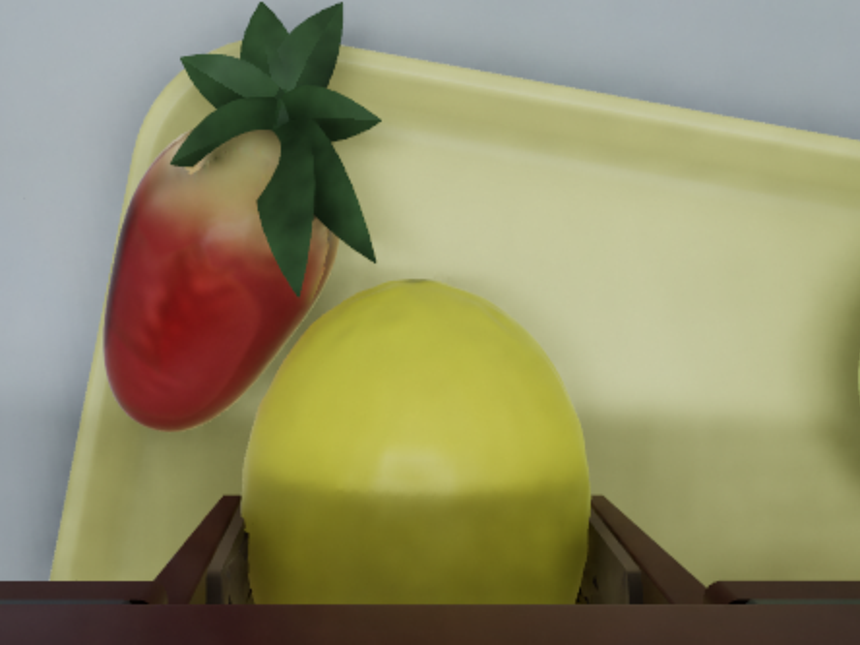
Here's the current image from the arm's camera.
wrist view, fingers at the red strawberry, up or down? up
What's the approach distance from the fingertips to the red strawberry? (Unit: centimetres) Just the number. 0.9
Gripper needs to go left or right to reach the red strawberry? left
